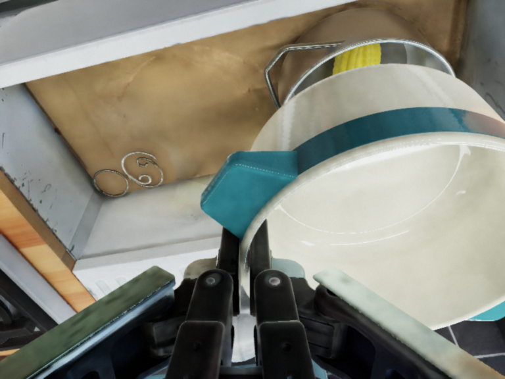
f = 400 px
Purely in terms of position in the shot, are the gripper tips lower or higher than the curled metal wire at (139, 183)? lower
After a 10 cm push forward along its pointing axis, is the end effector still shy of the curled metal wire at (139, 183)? yes
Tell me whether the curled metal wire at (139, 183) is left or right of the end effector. left
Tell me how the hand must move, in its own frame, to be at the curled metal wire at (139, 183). 10.5 cm left, 7.2 cm down, 19.2 cm forward
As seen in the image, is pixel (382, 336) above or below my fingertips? below
